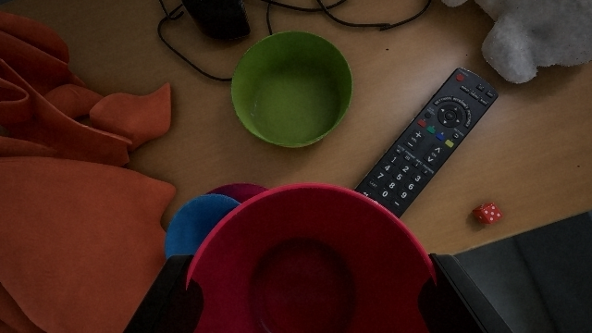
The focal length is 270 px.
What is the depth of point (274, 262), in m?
0.15
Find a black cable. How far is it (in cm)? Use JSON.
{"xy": [384, 28], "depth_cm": 30.8}
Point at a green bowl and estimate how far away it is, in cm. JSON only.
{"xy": [302, 86], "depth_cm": 30.6}
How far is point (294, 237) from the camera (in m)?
0.15
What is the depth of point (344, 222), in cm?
10.9
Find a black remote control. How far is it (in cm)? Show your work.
Location: (438, 134)
Edges: (407, 125), (448, 158)
Size in pixels = √((448 - 407)² + (158 - 125)²) = 53 px
True size ≈ 4.9 cm
Distance = focal length × true size / size in pixels = 270 × 4.9 / 53 = 25.0 cm
